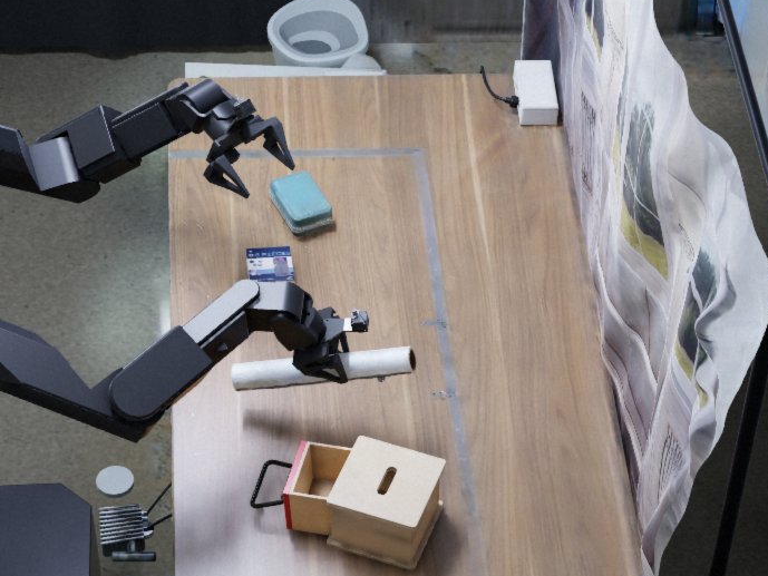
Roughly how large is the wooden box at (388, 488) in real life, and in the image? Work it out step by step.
Physical size ≈ 18.5 cm
Edge pixels: (368, 557), (401, 446)
Size in the image = sqrt((401 - 368)^2 + (557 - 446)^2) = 116 px
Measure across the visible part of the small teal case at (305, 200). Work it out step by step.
Physical size ≈ 8.6 cm
Edge pixels: (280, 217), (320, 190)
Size in the image = sqrt((320 - 280)^2 + (217 - 190)^2) = 48 px
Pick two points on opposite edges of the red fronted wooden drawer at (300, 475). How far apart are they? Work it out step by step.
Physical size ≈ 14.4 cm
Edge pixels: (288, 528), (308, 441)
Size in the image = sqrt((308 - 288)^2 + (528 - 441)^2) = 89 px
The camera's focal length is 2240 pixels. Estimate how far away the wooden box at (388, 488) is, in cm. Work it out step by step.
Distance = focal length * physical size / size in the image = 2240 * 18.5 / 116 = 357.2 cm
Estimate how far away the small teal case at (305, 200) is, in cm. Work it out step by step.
Distance = focal length * physical size / size in the image = 2240 * 8.6 / 48 = 401.3 cm
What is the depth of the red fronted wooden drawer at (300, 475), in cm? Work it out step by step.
Distance = focal length * physical size / size in the image = 2240 * 14.4 / 89 = 362.4 cm
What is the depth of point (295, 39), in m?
5.41
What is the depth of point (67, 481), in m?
4.74
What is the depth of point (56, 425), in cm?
483.7
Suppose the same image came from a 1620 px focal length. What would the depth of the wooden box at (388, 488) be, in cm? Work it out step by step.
Distance = focal length * physical size / size in the image = 1620 * 18.5 / 116 = 258.4 cm
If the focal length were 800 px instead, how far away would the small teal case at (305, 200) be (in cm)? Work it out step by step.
Distance = focal length * physical size / size in the image = 800 * 8.6 / 48 = 143.3 cm
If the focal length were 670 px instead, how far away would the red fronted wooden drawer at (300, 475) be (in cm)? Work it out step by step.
Distance = focal length * physical size / size in the image = 670 * 14.4 / 89 = 108.4 cm
